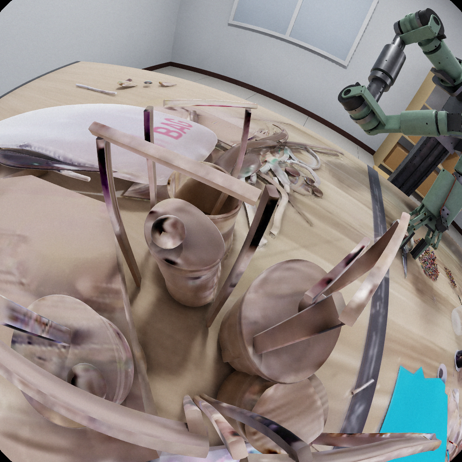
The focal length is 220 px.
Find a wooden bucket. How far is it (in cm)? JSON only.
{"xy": [182, 253], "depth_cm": 15.1}
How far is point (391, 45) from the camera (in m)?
0.329
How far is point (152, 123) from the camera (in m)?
0.155
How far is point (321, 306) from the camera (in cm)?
7.7
